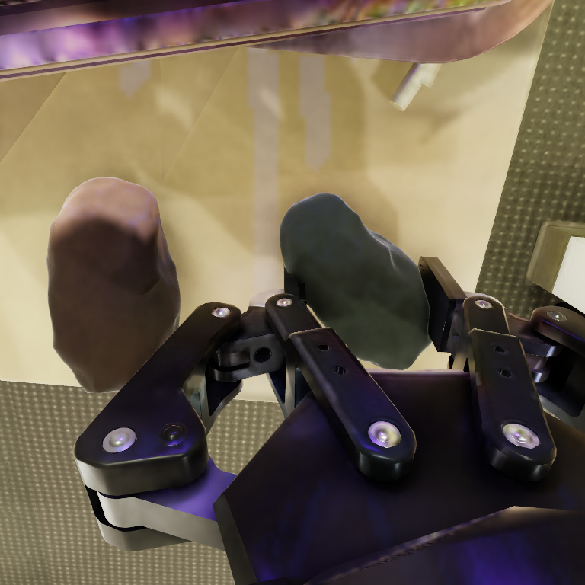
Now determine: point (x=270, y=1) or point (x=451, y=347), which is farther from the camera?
Point (x=451, y=347)
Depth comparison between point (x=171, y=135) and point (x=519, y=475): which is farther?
Point (x=171, y=135)
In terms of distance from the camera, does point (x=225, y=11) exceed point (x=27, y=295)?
No
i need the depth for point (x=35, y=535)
1337 mm
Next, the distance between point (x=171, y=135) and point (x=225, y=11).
58 mm
